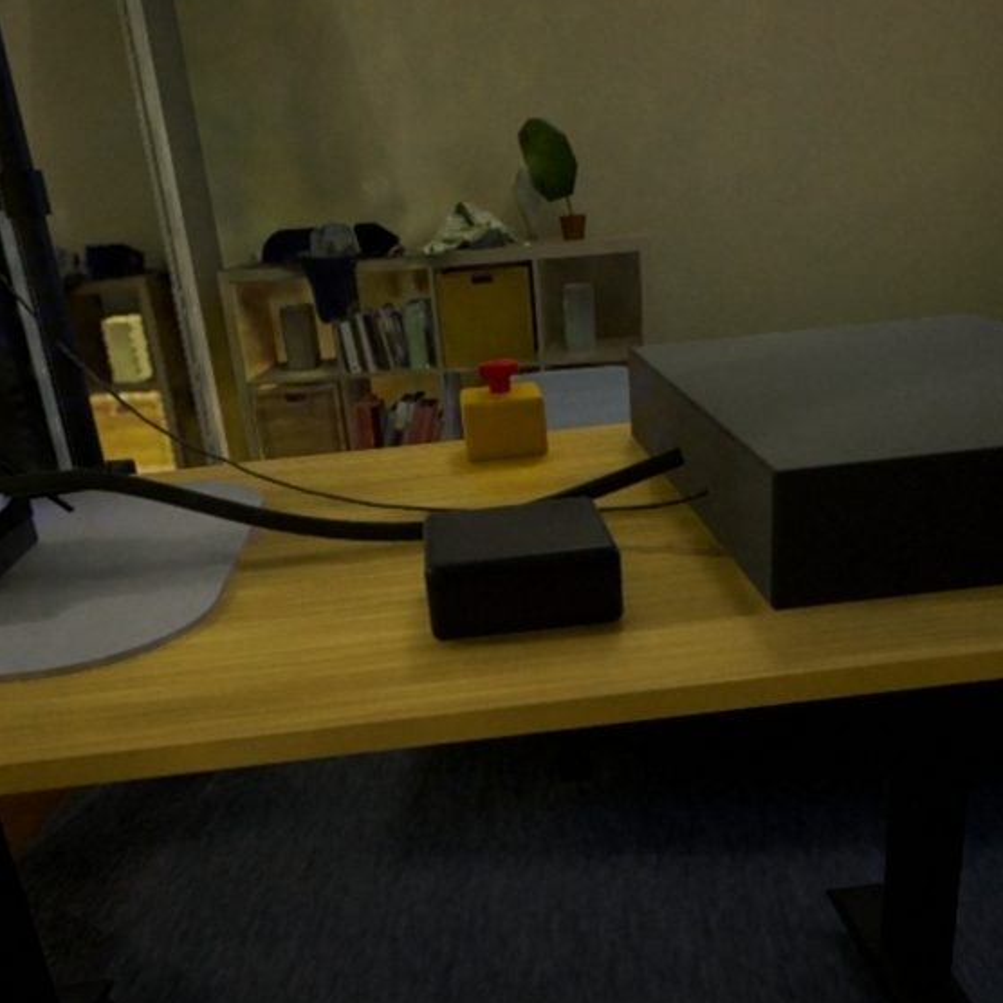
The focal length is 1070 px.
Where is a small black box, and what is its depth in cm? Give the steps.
Pixel: (509, 554)
Edges: (424, 579), (620, 557)
Size in pixels = √((620 - 424)² + (579 - 557)²) = 197 px
Real size ≈ 11.8 cm
Distance from the camera = focal length · real size / size in pixels = 1070 · 11.8 / 197 = 64.1 cm
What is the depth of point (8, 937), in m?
1.151
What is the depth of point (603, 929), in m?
1.518
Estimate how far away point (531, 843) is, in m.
1.725
